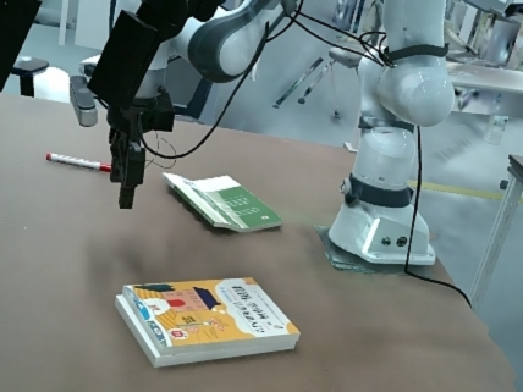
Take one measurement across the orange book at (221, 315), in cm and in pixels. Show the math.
Physical size: about 23.5 cm
Endpoints: (138, 321), (282, 311)
Apparent size = sqrt((282 - 138)^2 + (321 - 311)^2) = 144 px
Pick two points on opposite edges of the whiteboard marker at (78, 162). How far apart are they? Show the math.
Physical size: about 11.4 cm
Endpoints: (46, 156), (100, 166)
Apparent size = sqrt((100 - 46)^2 + (166 - 156)^2) = 55 px
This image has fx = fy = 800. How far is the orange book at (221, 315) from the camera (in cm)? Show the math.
Distance = focal length * physical size / apparent size = 800 * 23.5 / 144 = 130.6 cm
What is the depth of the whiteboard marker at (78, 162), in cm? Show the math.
Distance = focal length * physical size / apparent size = 800 * 11.4 / 55 = 165.8 cm
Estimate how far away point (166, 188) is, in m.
1.728
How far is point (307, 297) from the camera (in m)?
1.423
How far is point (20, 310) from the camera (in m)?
1.190
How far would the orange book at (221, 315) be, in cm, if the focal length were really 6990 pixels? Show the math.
Distance = focal length * physical size / apparent size = 6990 * 23.5 / 144 = 1140.7 cm
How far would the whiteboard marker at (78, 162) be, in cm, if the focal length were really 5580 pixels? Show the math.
Distance = focal length * physical size / apparent size = 5580 * 11.4 / 55 = 1156.6 cm
